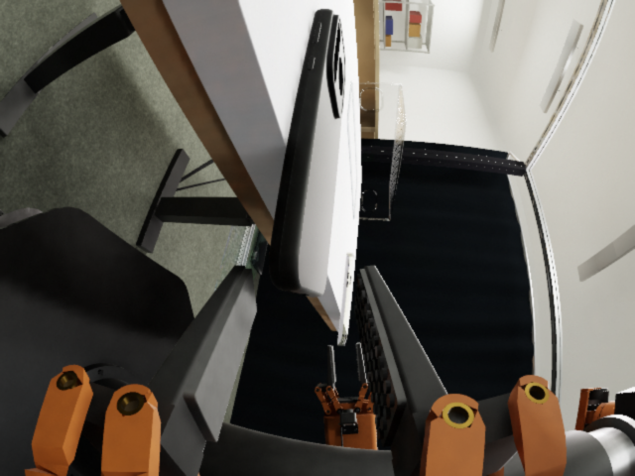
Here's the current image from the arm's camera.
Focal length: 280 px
Prompt: Depth reading at the black phone case seen at column 317, row 172? Measure in inches. Answer in JSON.
Response: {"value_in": 4.7}

Prompt: I want to know how far the clear plastic tray seen at column 380, row 158 is from point column 518, row 359. Measure in inches. Answer in JSON.
Response: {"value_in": 66.5}

Prompt: What's the range from the camera to the translucent lavender phone case seen at column 346, row 289? Measure in inches. Answer in JSON.
Response: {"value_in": 16.6}

